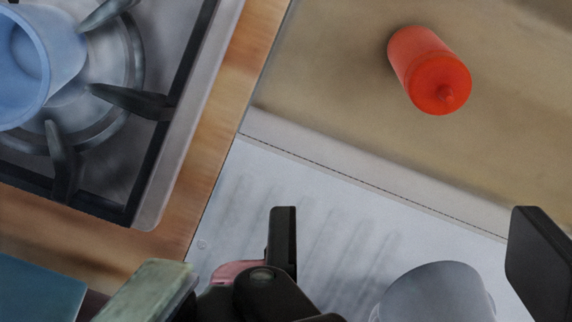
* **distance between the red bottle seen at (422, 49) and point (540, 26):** 11.5 centimeters
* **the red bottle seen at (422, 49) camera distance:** 32.8 centimeters
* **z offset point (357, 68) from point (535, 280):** 25.9 centimeters
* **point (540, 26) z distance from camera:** 39.3 centimeters
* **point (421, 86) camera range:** 31.1 centimeters
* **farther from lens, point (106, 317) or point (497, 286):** Point (497, 286)
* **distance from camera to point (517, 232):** 15.8 centimeters
